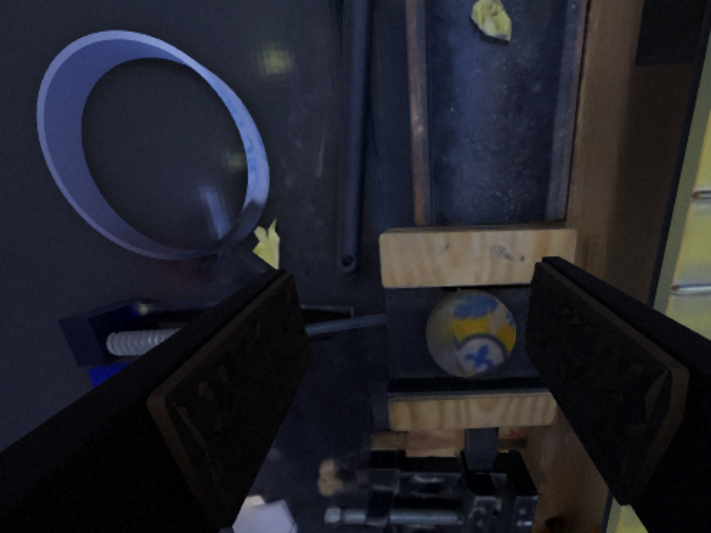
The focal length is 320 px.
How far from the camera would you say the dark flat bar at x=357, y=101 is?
It's roughly 0.176 meters from the lens.
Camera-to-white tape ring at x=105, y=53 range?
Looks like 0.201 meters.
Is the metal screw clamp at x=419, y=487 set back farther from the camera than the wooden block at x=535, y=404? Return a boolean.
true
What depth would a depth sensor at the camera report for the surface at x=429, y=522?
About 0.166 meters from the camera.
